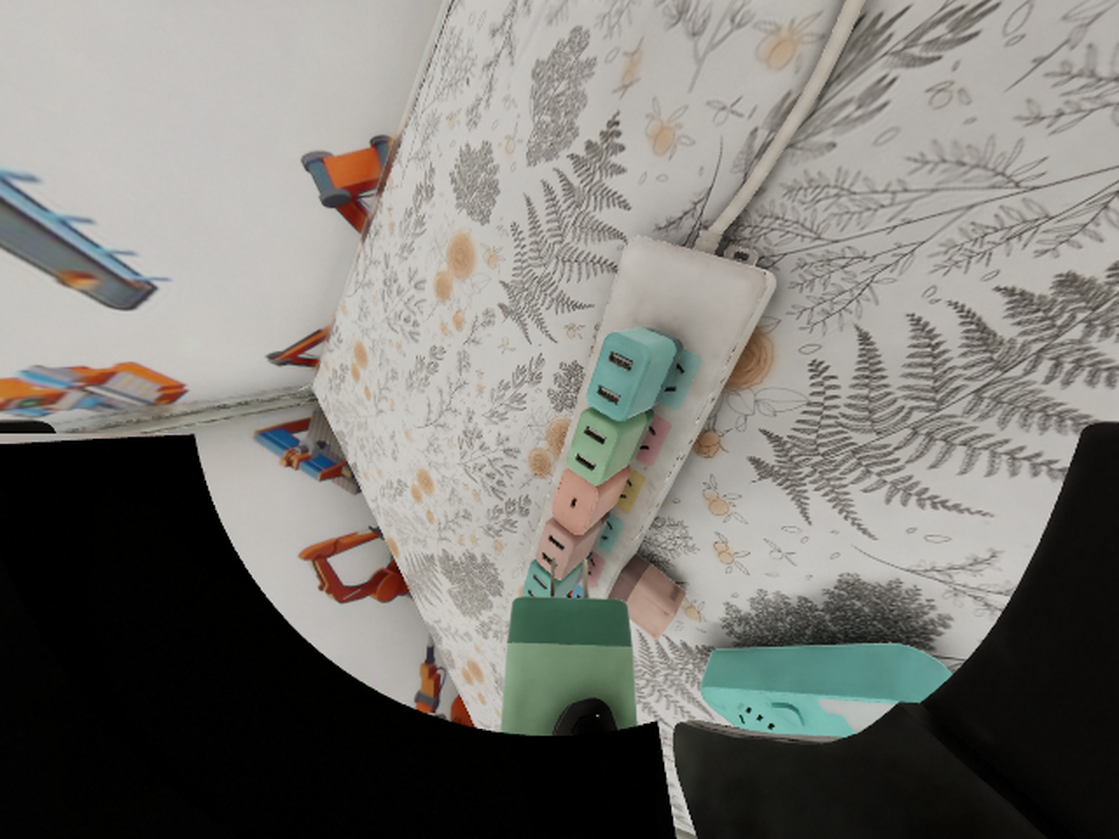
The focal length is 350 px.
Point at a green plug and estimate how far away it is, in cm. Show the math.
Position in the image: (560, 672)
Edges: (507, 646), (632, 646)
Size in the image = 632 - 507 = 125 px
Physical size ~ 4.0 cm
Distance = focal length * physical size / size in the image = 350 * 4.0 / 125 = 11.2 cm
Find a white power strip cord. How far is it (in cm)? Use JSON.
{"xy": [756, 179], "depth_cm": 17.1}
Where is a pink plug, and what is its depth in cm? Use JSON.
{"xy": [649, 589], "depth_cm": 25.1}
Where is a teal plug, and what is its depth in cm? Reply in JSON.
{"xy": [644, 376], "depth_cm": 16.2}
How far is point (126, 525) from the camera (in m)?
0.01
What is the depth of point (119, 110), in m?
0.25
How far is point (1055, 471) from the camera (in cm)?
14.2
